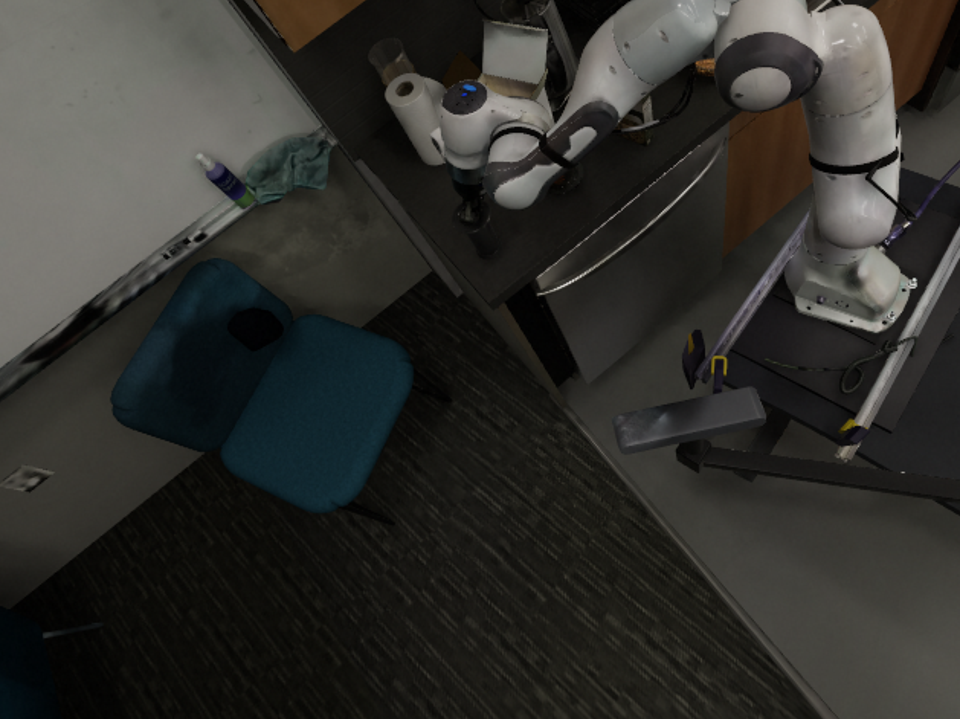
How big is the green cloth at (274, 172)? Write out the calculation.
Physical size ≈ 21.8 cm
Edges: (245, 182), (329, 156)
Size in the image = √((329 - 245)² + (182 - 156)²) = 88 px
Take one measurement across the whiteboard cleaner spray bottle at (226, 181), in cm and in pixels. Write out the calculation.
Physical size ≈ 18.7 cm
Edges: (197, 154), (251, 204)
Size in the image = √((251 - 197)² + (204 - 154)²) = 74 px
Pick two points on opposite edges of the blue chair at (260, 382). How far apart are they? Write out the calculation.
Physical size ≈ 64.7 cm
Edges: (149, 331), (386, 441)
Size in the image = √((386 - 149)² + (441 - 331)²) = 261 px
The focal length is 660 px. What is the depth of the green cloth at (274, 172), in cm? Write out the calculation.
Depth = focal length · physical size / size in the image = 660 · 21.8 / 88 = 163.5 cm
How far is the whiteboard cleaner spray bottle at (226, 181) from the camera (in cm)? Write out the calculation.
Depth = focal length · physical size / size in the image = 660 · 18.7 / 74 = 166.8 cm
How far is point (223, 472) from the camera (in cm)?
233.8
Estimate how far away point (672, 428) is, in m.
0.775
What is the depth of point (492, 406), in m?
2.203
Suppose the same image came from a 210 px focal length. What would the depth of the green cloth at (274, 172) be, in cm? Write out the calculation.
Depth = focal length · physical size / size in the image = 210 · 21.8 / 88 = 52.0 cm
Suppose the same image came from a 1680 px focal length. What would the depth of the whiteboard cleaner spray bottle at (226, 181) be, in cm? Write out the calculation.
Depth = focal length · physical size / size in the image = 1680 · 18.7 / 74 = 424.5 cm
